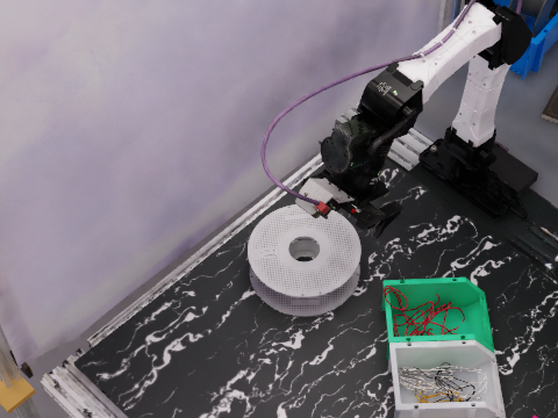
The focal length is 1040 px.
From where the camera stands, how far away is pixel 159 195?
1.813 metres

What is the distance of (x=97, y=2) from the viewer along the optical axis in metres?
1.393

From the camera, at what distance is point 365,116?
1577 mm

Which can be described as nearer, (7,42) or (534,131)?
(7,42)

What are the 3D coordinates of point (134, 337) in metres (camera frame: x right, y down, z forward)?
(-0.251, 0.223, 1.816)

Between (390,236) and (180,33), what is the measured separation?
59.7 cm

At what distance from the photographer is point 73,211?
5.484 feet

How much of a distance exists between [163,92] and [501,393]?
2.395 feet

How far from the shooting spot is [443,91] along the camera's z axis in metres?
2.151

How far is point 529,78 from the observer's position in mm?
2167

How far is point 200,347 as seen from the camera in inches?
70.83

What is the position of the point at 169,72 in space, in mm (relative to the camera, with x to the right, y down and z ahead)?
(-169, -210, 1608)

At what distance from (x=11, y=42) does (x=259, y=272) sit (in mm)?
657

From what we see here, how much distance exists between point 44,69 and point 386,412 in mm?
781

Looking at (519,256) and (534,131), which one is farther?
(534,131)

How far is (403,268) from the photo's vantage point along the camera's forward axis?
6.187 feet

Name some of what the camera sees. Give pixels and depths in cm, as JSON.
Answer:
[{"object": "white round plastic spool", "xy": [328, 264], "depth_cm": 181.6}]
